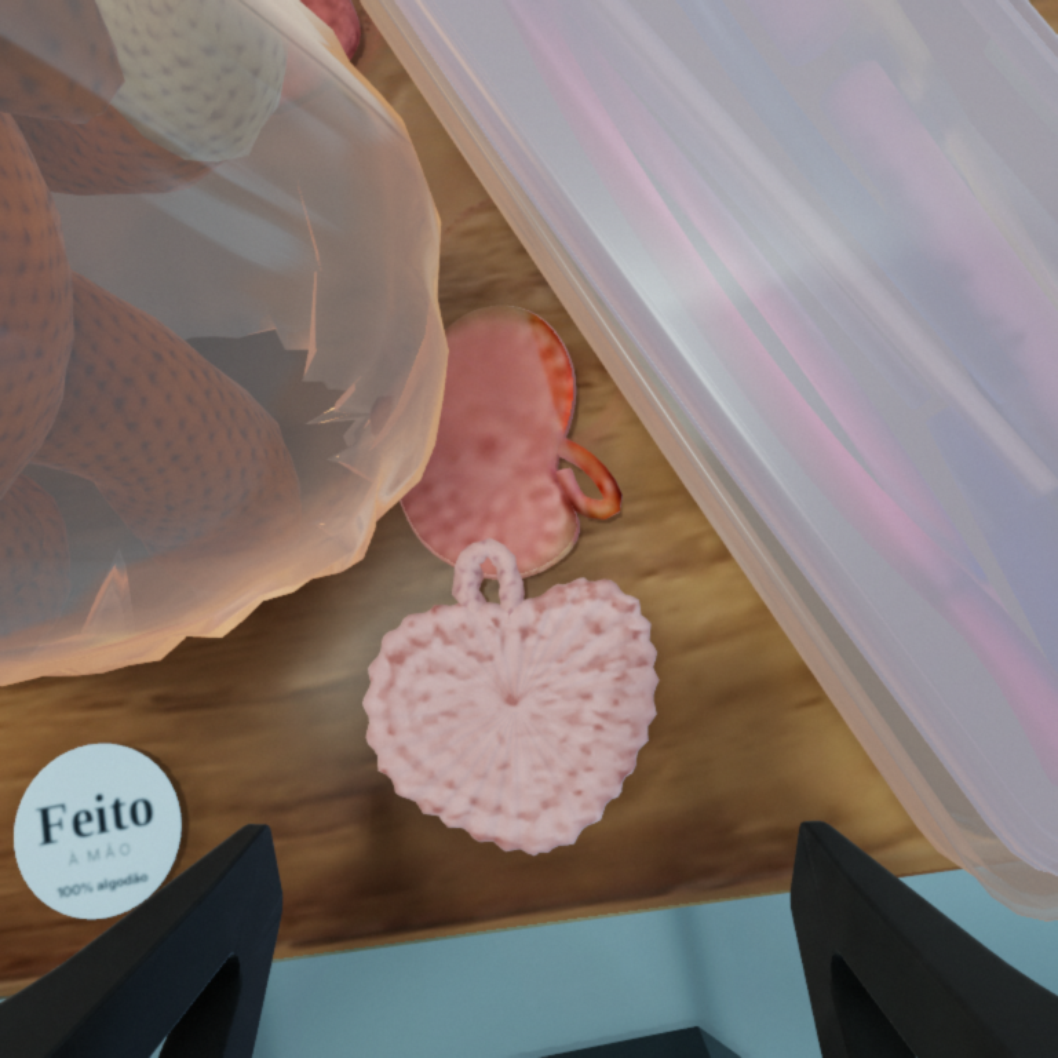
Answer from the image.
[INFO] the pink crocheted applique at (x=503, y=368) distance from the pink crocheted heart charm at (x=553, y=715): 2.4 inches
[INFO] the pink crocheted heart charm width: 1.9 inches
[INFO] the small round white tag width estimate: 1.1 inches
